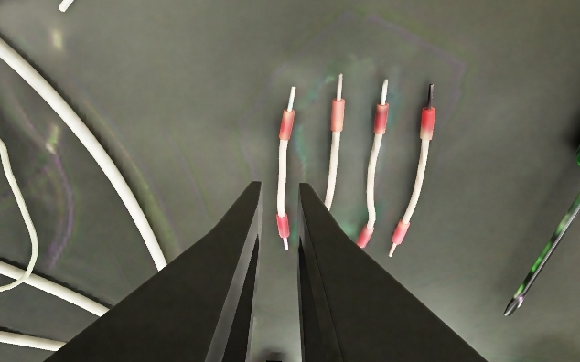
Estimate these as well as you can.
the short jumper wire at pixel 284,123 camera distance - 13 centimetres
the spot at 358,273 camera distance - 7 centimetres
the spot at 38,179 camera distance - 14 centimetres
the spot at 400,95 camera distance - 12 centimetres
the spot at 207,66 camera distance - 12 centimetres
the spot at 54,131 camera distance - 13 centimetres
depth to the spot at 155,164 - 14 centimetres
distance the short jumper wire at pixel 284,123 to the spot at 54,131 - 8 centimetres
